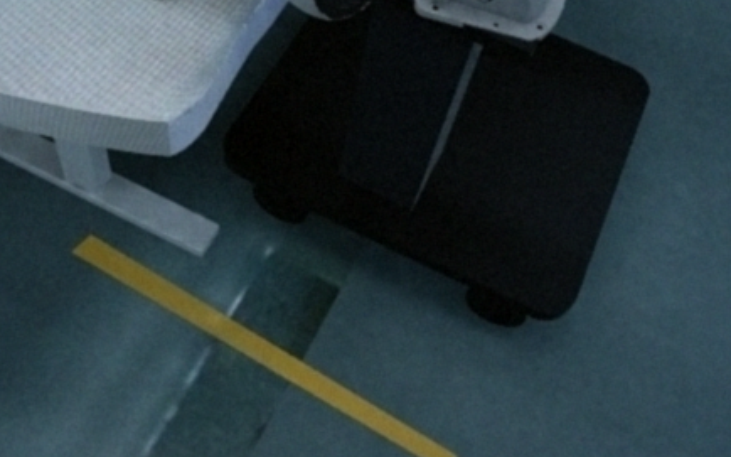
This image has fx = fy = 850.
[request] Estimate the extra distance from the camera to the point at 44,155 compared with the point at 147,5.
[reply] 66.8 cm
[request] How far does the point at 68,16 lie from the point of view of this shot?
[reply] 98.7 cm
[request] How much distance separates the camera from the point at 428,201?
[reply] 161.4 cm
[request] How far away does the point at 120,80 sit from the point where this was shot?
[reply] 95.2 cm
[request] Estimate the extra distance from the camera to the point at 63,162 compared with the point at 462,75.
[reply] 46.5 cm
